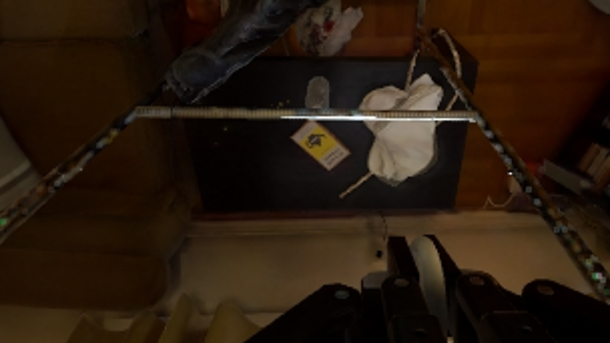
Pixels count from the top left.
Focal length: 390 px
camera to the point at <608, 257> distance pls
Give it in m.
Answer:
1.58
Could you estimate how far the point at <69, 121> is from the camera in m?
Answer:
1.33
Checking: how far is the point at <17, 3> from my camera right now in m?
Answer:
1.16
